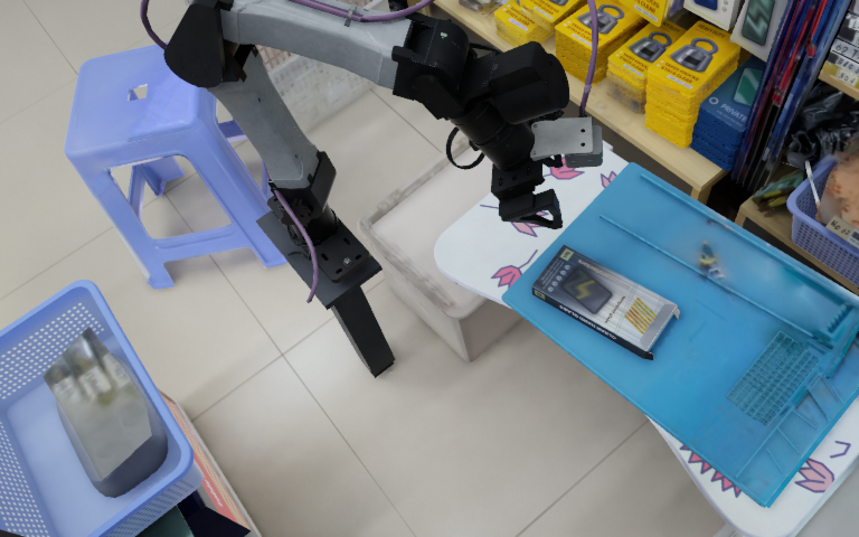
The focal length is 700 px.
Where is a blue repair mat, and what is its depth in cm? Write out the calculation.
Position in the image: (772, 317)
Endpoints: (577, 217), (836, 422)
Apparent span = √((836 - 577)² + (422 - 217)²) = 330 px
Physical span ≈ 42.7 cm
Distance from the camera = focal length × physical span / apparent span = 700 × 42.7 / 330 = 90.6 cm
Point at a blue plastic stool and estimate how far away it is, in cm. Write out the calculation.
Position in the image: (156, 133)
Endpoints: (99, 56), (223, 251)
Apparent span = √((223 - 99)² + (251 - 56)²) = 231 px
Physical span ≈ 47.4 cm
Distance from the camera = focal length × physical span / apparent span = 700 × 47.4 / 231 = 143.6 cm
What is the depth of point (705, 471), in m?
0.845
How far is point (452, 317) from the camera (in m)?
1.250
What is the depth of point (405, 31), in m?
0.695
